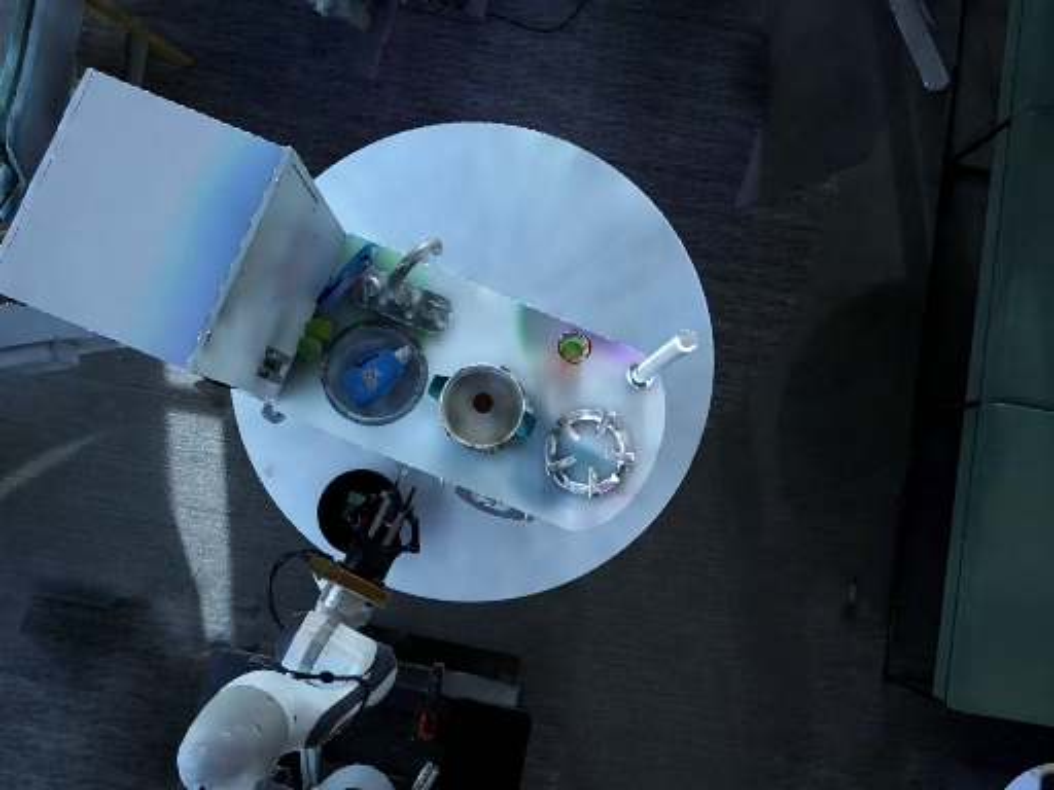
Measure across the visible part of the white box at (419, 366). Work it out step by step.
Real span: about 91.6 cm
Edge pixels: (18, 207), (654, 459)
Span in pixels = sqrt((654 - 18)^2 + (459 - 207)^2) = 684 px
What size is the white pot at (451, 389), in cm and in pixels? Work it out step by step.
Real span: about 13.3 cm
Edge pixels: (440, 418), (522, 394)
Span in pixels = sqrt((522 - 440)^2 + (418 - 394)^2) = 85 px
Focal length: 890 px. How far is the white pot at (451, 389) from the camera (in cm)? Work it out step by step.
Depth = focal length * real span / span in pixels = 890 * 13.3 / 85 = 139.3 cm
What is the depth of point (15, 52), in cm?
162.2
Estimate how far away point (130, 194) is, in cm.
101.4
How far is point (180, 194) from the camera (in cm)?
101.6
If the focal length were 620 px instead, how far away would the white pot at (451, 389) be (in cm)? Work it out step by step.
Depth = focal length * real span / span in pixels = 620 * 13.3 / 85 = 97.0 cm
